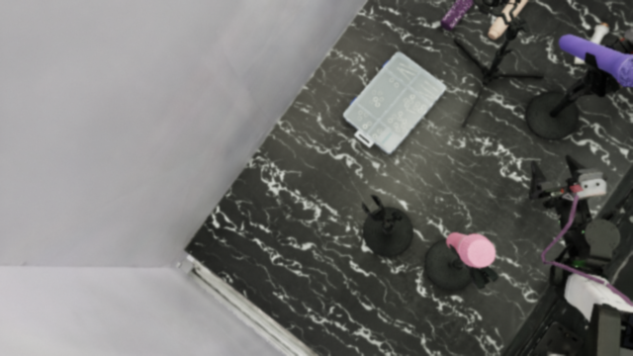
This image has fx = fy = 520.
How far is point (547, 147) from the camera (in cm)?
115.3
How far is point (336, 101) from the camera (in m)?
1.24
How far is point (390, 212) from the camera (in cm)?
116.3
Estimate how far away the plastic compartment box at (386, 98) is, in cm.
122.5
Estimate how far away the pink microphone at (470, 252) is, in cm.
72.1
